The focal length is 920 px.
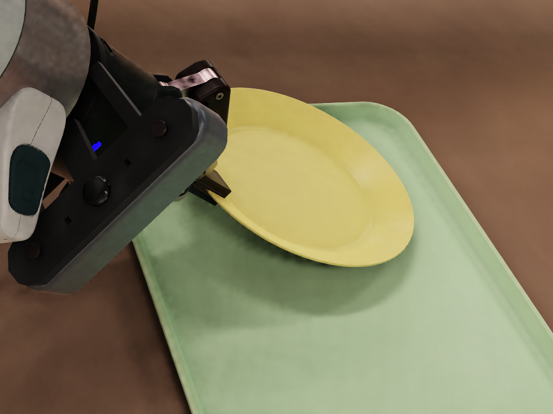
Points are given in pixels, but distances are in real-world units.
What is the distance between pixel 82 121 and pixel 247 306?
19.8cm

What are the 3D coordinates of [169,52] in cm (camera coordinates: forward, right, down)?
(78.1, -9.1, -13.2)

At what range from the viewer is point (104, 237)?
0.430 meters

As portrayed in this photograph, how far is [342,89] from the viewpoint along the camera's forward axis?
804 millimetres

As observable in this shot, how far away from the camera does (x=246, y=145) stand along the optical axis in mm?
682

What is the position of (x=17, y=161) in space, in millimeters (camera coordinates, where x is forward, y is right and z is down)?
(408, -115, -20)

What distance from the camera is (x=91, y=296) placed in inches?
22.65

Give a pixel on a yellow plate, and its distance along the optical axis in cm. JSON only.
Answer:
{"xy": [318, 197], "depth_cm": 67.3}

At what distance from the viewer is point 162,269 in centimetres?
60.2

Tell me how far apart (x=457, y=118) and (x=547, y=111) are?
10.6 cm

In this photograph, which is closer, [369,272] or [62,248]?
[62,248]

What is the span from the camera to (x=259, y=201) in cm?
63.9

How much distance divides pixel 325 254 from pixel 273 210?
51 mm

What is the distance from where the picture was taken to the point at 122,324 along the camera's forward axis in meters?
0.565

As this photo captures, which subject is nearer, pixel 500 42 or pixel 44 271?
pixel 44 271

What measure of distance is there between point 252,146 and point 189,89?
164mm

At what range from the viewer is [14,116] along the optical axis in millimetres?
403

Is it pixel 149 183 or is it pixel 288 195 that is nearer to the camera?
pixel 149 183
